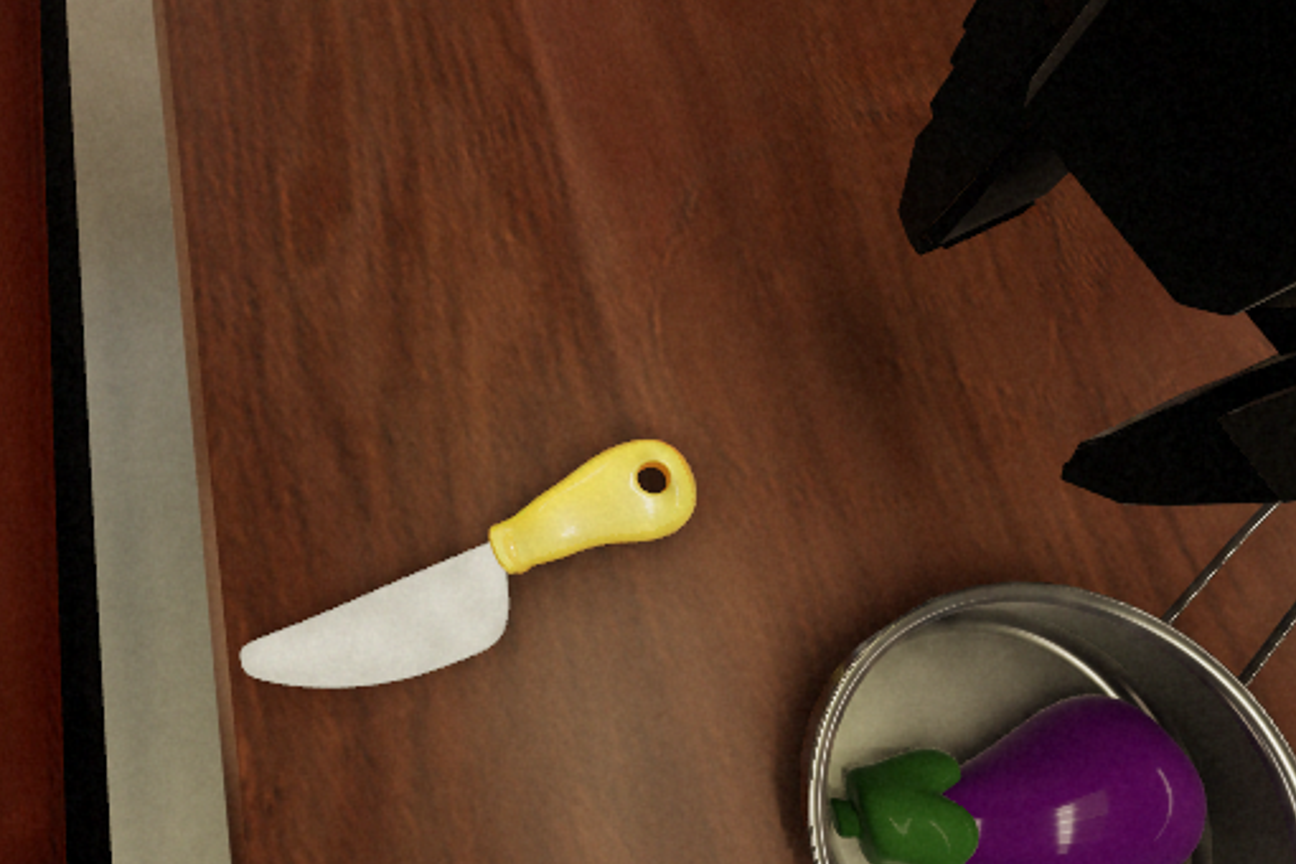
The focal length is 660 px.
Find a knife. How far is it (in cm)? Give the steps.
Pixel: (435, 613)
Edge pixels: (293, 686), (690, 471)
Size in the image = sqrt((690 - 293)^2 + (686 - 471)^2) = 451 px
Physical size ≈ 11.8 cm
Depth = focal length * physical size / size in the image = 660 * 11.8 / 451 = 17.3 cm
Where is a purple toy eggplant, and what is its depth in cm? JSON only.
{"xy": [931, 811], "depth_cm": 14.3}
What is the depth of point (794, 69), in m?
0.210
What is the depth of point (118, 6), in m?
1.150
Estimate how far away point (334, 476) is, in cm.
19.0
